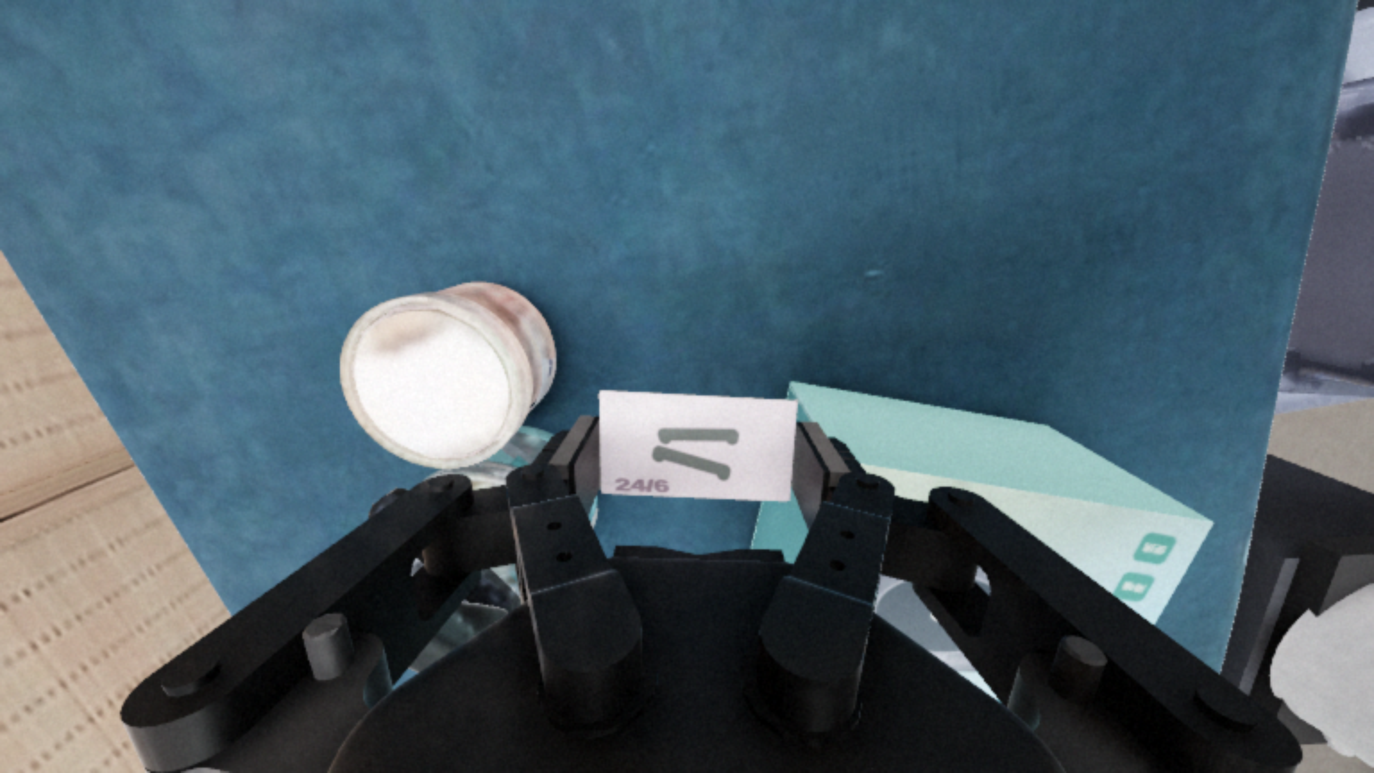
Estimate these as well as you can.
(1) What is the maximum extent of the small white box at (x=668, y=435) in inches?
Solution: Lengthwise, the small white box at (x=668, y=435) comes in at around 2.3 inches.
